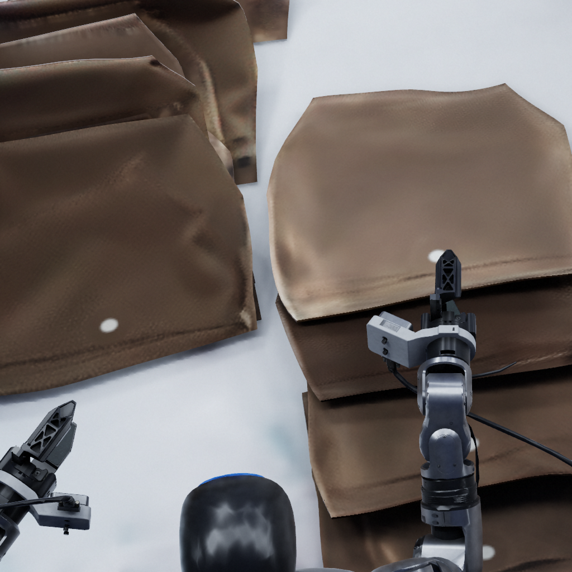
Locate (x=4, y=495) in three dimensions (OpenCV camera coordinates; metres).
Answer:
(-0.303, 0.226, 2.156)

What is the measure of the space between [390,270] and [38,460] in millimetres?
541

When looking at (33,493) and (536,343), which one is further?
(536,343)

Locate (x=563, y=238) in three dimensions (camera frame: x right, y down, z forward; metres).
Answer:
(0.341, -0.058, 2.454)

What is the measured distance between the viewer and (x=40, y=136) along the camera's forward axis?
2.463 meters

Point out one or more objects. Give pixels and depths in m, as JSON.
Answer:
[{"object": "bag", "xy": [345, 239], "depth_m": 2.477}]

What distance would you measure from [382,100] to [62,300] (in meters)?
0.484

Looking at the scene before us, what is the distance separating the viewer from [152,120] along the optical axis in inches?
97.65

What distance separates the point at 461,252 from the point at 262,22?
0.436 metres

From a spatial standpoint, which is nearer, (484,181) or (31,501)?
(31,501)

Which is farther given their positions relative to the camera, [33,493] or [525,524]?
[525,524]

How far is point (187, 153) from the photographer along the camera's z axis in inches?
97.86

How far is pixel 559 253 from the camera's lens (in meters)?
2.443

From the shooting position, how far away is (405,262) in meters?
2.458

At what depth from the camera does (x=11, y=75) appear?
2.451m

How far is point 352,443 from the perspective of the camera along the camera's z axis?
7.808 feet

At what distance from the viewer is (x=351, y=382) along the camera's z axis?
239.6 centimetres

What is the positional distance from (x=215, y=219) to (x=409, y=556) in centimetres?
48.1
